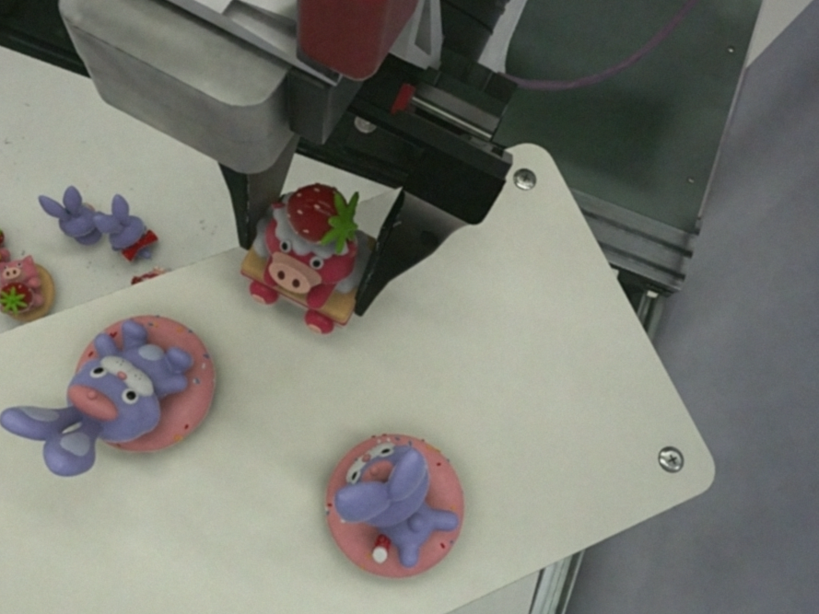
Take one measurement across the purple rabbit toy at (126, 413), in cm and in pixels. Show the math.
Actual size ≈ 5.6 cm
Edge pixels: (80, 357), (156, 450)
Apparent size = √((156 − 80)² + (450 − 357)²) = 120 px
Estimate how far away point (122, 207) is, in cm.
62.2
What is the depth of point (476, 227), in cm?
34.4
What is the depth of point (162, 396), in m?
0.290
